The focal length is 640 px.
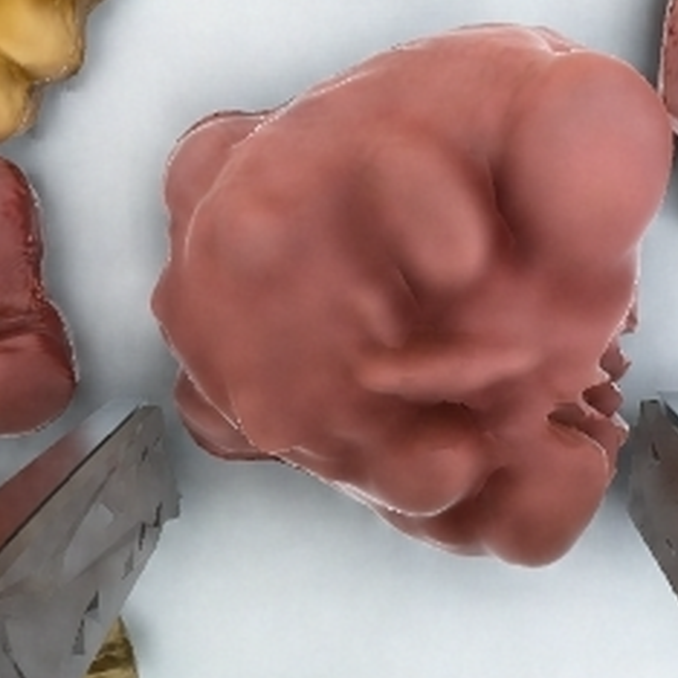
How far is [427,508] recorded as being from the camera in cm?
4.6

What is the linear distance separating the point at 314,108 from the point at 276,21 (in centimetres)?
1.9

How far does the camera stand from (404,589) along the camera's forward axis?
0.076 m

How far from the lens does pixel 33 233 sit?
0.207ft

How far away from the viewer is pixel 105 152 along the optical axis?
6.5 centimetres

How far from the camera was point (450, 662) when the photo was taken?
0.260 feet

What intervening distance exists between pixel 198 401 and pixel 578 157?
0.137ft

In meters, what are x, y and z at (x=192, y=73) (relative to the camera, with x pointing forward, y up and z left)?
(0.062, 0.028, 0.016)

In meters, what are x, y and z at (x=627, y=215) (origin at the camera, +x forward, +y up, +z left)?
(0.038, 0.008, -0.019)

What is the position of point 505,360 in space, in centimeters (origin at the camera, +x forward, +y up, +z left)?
(4.1, -0.1, -1.1)

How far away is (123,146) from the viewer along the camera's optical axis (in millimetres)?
65

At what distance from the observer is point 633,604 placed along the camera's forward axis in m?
0.074

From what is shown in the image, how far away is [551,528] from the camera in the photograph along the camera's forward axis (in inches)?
1.75

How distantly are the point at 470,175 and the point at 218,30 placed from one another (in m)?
0.037

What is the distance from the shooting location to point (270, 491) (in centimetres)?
7.4

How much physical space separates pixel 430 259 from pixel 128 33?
4.6 centimetres

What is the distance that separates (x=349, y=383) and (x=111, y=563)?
31mm
